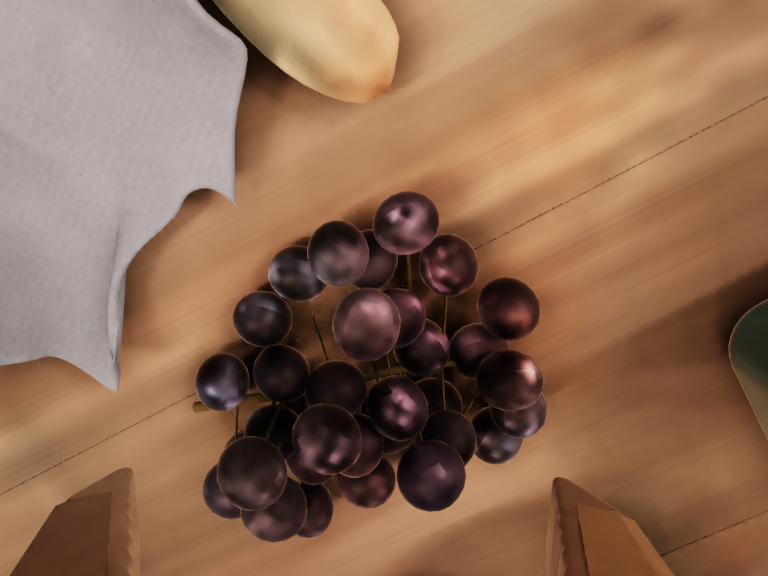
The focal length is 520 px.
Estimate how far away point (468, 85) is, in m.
0.168
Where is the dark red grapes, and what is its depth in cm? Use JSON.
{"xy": [372, 328], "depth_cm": 13.4}
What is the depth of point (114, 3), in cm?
14.5
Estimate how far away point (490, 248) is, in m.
0.180
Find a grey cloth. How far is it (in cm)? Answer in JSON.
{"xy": [69, 87], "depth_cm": 15.2}
